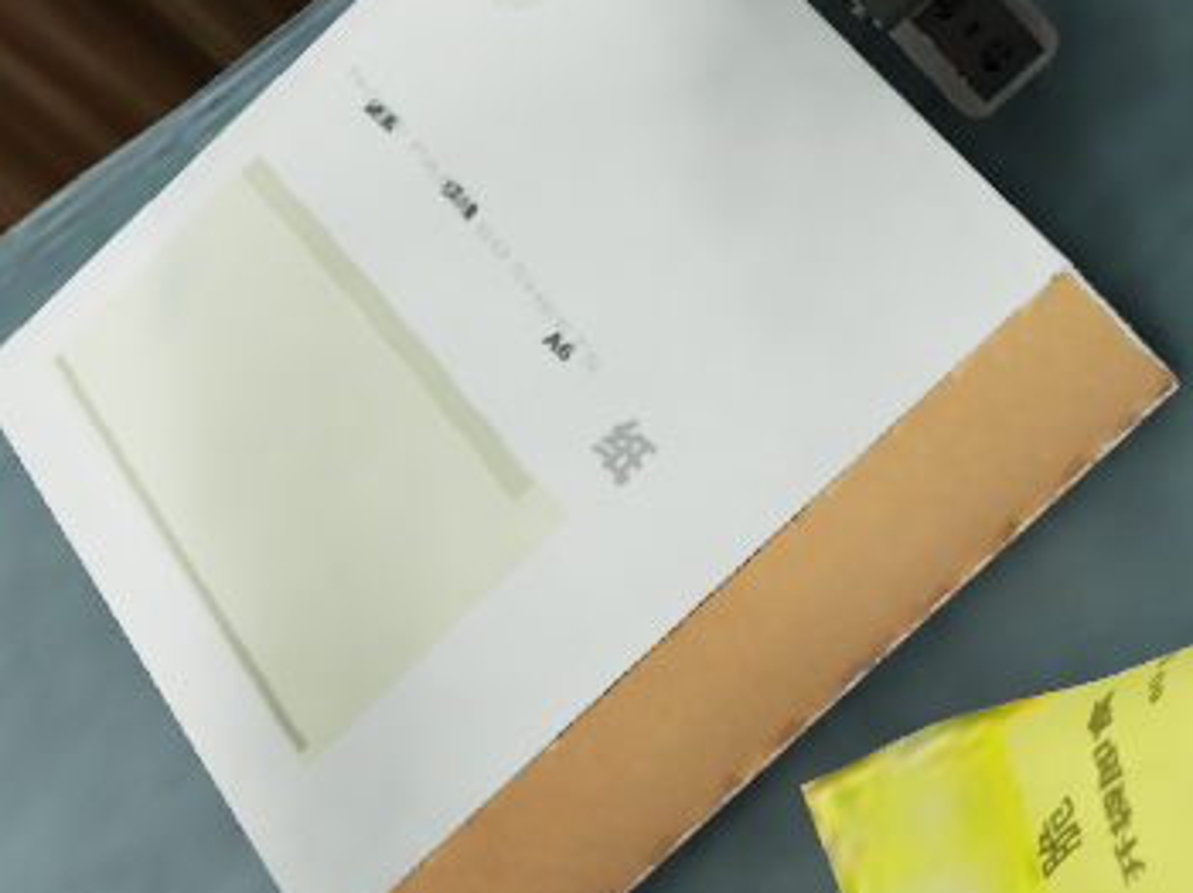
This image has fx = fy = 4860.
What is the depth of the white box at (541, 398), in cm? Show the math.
Physical size ≈ 17.4 cm
Opposite edges: (184, 727), (886, 82)
Size in pixels = √((886 - 184)² + (727 - 82)²) = 953 px
Depth = focal length · physical size / size in pixels = 4860 · 17.4 / 953 = 88.7 cm
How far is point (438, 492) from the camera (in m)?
0.895
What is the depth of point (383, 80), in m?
0.974
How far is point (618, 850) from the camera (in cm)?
85.9
